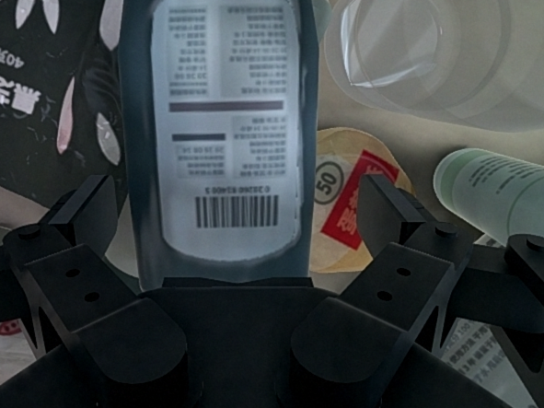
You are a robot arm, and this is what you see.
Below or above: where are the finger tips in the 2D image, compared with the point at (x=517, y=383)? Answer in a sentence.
In the 2D image, the finger tips are above the point at (x=517, y=383).

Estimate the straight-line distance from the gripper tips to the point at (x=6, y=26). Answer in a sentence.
The separation between the fingertips and the point at (x=6, y=26) measures 11.2 centimetres.

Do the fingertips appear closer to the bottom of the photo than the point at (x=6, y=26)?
Yes.

